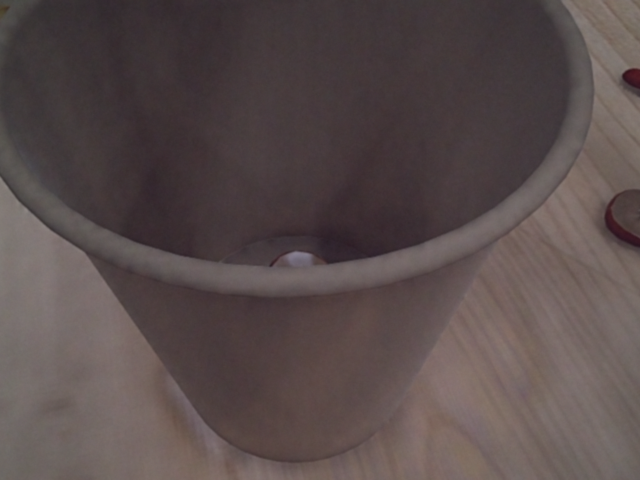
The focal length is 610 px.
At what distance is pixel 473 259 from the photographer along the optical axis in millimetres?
68

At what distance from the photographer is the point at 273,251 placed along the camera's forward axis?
0.148 m

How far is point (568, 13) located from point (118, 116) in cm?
6.8

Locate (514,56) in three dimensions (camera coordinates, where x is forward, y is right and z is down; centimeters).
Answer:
(8.6, 2.7, -2.6)

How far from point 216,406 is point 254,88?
0.059 meters

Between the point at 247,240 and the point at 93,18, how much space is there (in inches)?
2.73

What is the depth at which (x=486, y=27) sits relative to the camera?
0.090 m

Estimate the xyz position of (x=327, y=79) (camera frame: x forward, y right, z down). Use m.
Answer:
(0.116, 0.001, -0.031)

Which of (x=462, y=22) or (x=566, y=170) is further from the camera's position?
(x=462, y=22)

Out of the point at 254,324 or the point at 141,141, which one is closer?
the point at 254,324

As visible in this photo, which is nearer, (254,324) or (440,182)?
(254,324)

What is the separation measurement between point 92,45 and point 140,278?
4.5cm

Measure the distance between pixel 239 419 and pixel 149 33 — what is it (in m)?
0.065

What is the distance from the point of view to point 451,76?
0.100 meters

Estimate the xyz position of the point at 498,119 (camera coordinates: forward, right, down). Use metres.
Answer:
(0.092, 0.027, -0.018)

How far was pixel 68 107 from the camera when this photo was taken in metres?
0.086

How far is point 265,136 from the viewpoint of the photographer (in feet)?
0.413

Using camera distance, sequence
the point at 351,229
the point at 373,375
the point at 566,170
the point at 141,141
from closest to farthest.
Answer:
the point at 566,170
the point at 373,375
the point at 141,141
the point at 351,229

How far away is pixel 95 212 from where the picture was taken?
0.308 feet

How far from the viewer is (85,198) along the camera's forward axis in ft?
0.296

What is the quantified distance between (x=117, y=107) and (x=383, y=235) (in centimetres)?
6.5

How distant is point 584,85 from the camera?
6.8cm

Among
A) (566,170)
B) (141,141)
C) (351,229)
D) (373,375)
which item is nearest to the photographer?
(566,170)
